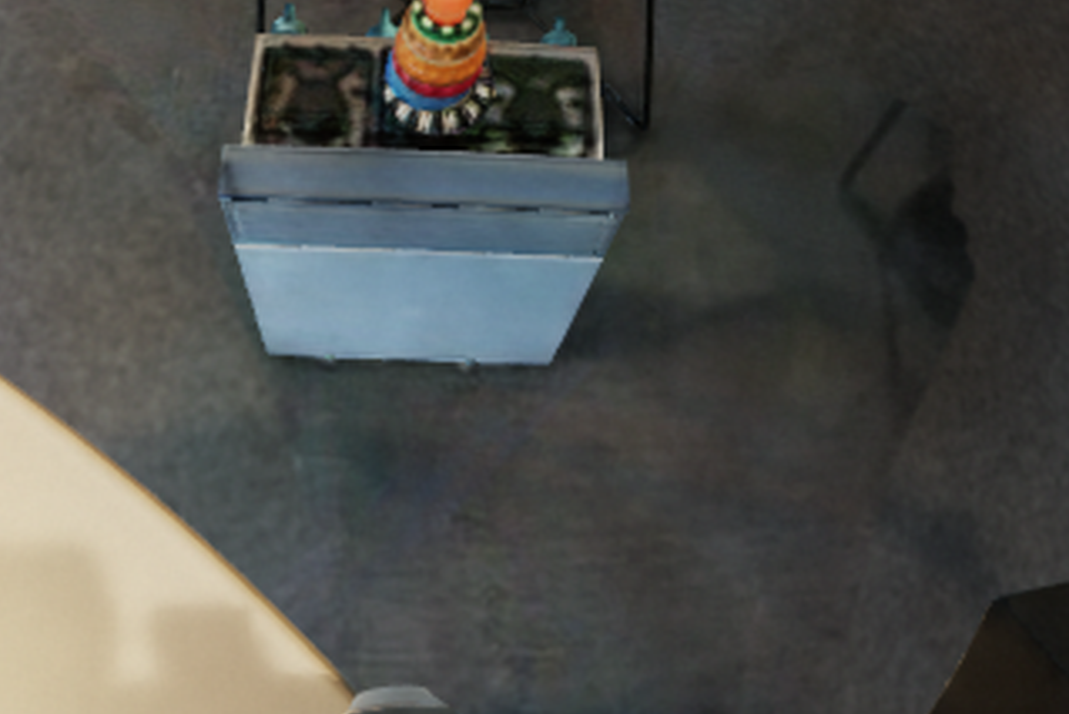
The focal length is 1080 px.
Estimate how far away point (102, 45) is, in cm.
154.5
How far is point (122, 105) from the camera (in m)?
1.509
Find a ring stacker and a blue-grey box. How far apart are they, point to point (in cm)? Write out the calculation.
Ring stacker: pixel (433, 72), depth: about 99.2 cm
Blue-grey box: pixel (313, 175), depth: about 95.0 cm
Offset across the image: about 14.9 cm
Depth offset = 99.2 - 95.0 = 4.2 cm
Distance = sqrt(offset across the image^2 + depth offset^2) = sqrt(14.9^2 + 4.2^2) = 15.5 cm
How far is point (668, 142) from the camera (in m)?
1.504
